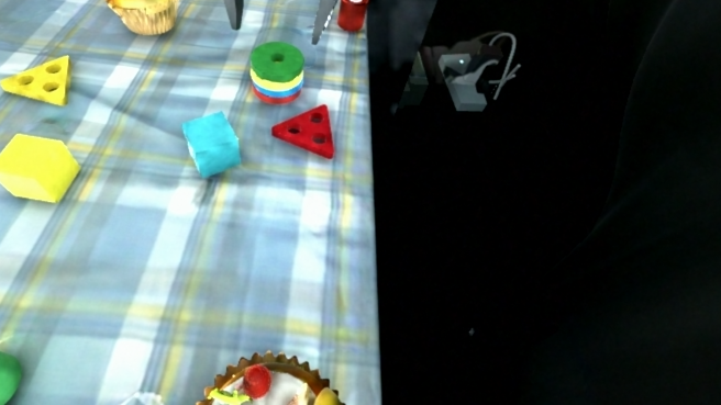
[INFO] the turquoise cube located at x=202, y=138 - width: 3 centimeters.
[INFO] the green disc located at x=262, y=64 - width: 4 centimeters.
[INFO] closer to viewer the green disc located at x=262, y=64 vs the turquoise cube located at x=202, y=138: The turquoise cube.
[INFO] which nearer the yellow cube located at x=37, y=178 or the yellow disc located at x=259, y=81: The yellow cube.
